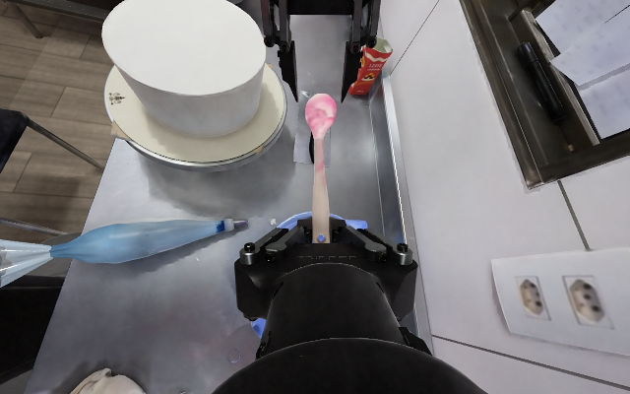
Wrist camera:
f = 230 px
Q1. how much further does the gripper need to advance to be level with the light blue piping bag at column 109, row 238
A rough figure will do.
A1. 10 centimeters

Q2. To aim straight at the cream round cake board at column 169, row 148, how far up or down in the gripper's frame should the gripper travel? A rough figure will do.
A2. 7 centimeters up

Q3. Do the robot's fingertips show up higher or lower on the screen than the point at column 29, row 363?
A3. higher

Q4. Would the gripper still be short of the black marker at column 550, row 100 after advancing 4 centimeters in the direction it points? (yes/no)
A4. yes

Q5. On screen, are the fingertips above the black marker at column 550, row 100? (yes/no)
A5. no

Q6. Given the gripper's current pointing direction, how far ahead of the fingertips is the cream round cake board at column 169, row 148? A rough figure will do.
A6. 14 centimeters

